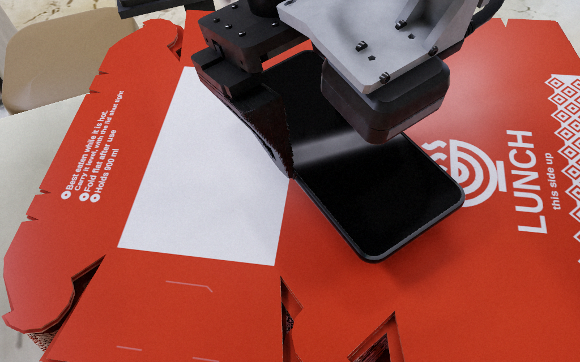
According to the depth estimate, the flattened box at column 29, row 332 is 11 in from the camera.
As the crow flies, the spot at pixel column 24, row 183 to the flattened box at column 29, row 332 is 10 in.
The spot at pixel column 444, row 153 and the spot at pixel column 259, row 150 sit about 5 in from each other.
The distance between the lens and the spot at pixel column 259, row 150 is 13 in.
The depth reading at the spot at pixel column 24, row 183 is 19 in.
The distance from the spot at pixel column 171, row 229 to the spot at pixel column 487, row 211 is 8 in.
